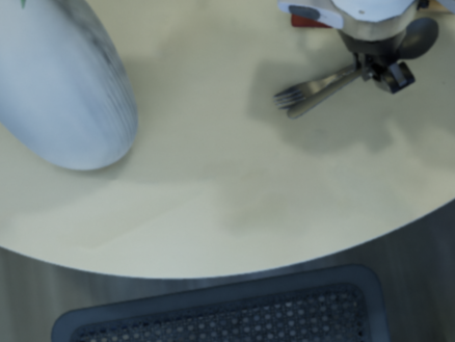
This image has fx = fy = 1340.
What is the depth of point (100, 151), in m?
1.434
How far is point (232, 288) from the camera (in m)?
1.796
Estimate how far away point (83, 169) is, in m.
1.544
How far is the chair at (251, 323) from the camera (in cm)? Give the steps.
Physical size ≈ 44.7 cm
Opposite edges: (54, 323), (388, 323)
Apparent size = 388 - 54 = 334 px
Distance from the camera = focal length · physical size / apparent size = 1340 · 44.7 / 334 = 179.3 cm
